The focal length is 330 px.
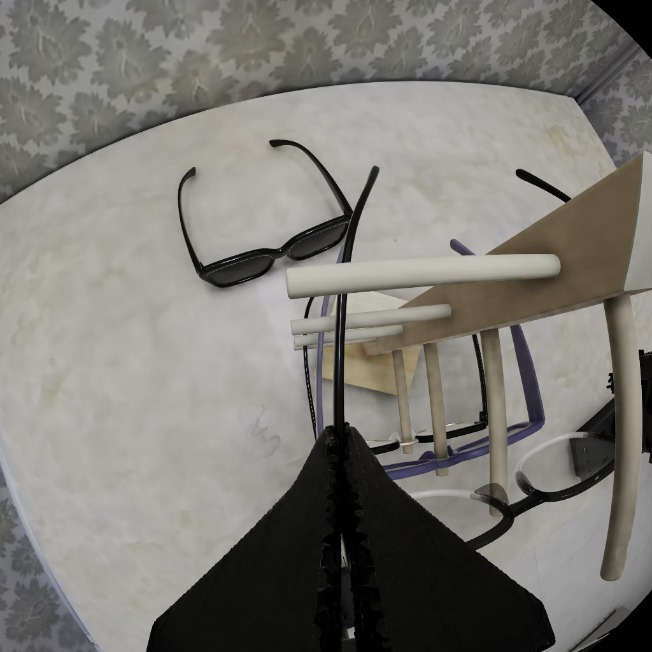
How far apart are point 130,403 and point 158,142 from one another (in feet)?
1.00

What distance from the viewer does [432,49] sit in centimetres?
34.8

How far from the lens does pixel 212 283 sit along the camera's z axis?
290mm

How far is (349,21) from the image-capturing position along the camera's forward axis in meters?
0.28

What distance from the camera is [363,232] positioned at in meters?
0.34

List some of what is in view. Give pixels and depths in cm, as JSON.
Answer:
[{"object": "wooden display rack", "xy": [582, 252], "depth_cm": 5.9}, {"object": "black sunglasses", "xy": [221, 272], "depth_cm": 28.0}]

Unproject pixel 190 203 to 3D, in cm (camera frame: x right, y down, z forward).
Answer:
(-14.7, -13.3, 32.4)

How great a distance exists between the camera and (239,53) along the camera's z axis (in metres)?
0.29

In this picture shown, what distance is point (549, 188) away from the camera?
12.1cm

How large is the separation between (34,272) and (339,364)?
1.373 feet

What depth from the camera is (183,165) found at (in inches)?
12.99

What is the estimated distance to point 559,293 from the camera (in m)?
0.07

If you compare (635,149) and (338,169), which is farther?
(635,149)

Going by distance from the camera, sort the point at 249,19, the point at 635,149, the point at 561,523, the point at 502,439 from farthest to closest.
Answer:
the point at 635,149, the point at 561,523, the point at 249,19, the point at 502,439

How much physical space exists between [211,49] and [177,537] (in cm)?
53.3

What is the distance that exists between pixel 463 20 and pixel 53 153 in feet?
1.92

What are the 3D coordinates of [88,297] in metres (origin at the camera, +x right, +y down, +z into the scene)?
(-0.258, -0.031, 0.298)

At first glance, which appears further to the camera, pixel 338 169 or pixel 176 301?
pixel 338 169
